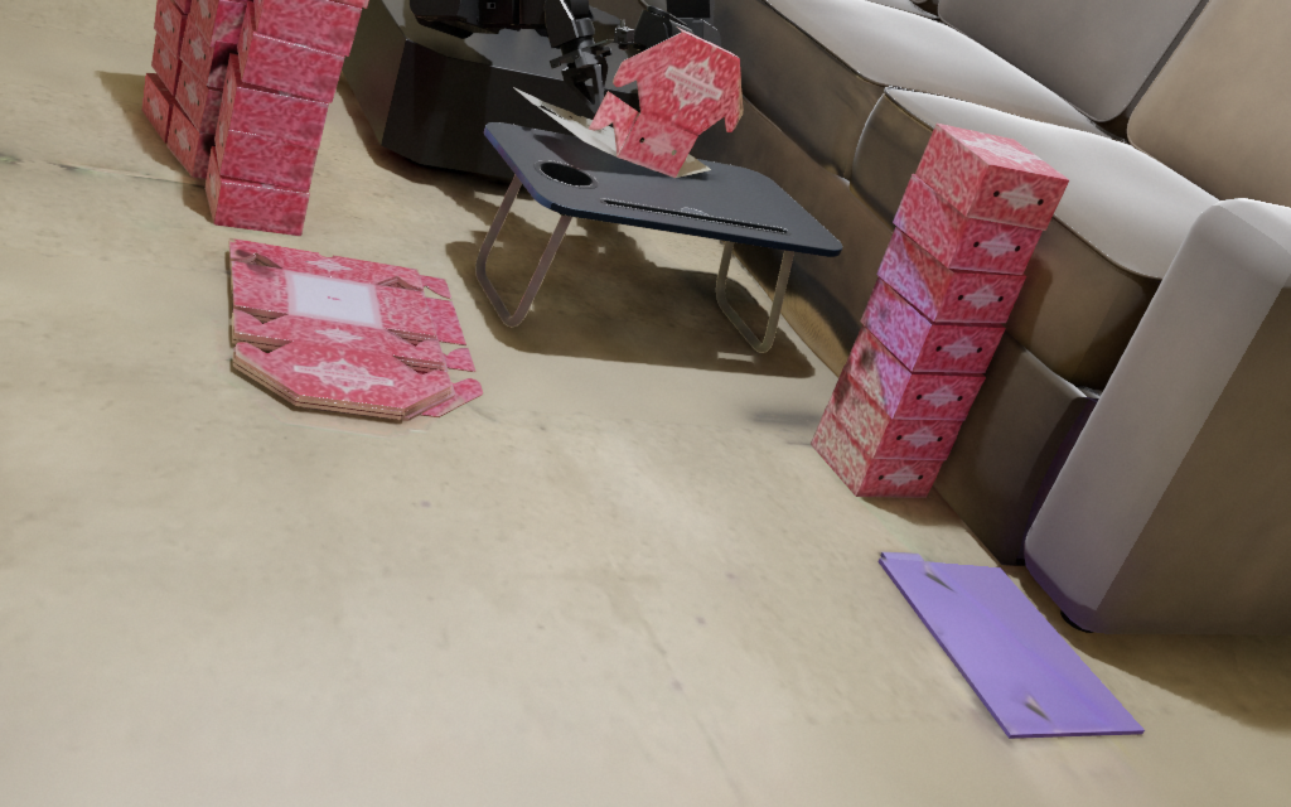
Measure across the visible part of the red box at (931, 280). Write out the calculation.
Actual size ≈ 19.9 cm
Endpoints: (881, 261), (1011, 310)
Size in the image = sqrt((1011 - 881)^2 + (310 - 261)^2) = 139 px
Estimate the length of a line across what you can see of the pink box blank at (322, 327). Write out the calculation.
Actual size ≈ 29.5 cm
Endpoints: (233, 313), (441, 347)
Size in the image = sqrt((441 - 233)^2 + (347 - 313)^2) = 211 px
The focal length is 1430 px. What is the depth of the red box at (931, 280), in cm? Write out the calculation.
Depth = focal length * actual size / size in the image = 1430 * 19.9 / 139 = 204.7 cm
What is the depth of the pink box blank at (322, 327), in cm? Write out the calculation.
Depth = focal length * actual size / size in the image = 1430 * 29.5 / 211 = 199.9 cm
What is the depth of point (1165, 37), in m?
2.611
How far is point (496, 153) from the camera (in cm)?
268.4
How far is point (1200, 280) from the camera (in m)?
1.798
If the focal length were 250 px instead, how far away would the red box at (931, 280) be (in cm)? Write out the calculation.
Depth = focal length * actual size / size in the image = 250 * 19.9 / 139 = 35.8 cm
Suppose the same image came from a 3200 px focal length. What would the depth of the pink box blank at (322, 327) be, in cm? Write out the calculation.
Depth = focal length * actual size / size in the image = 3200 * 29.5 / 211 = 447.4 cm
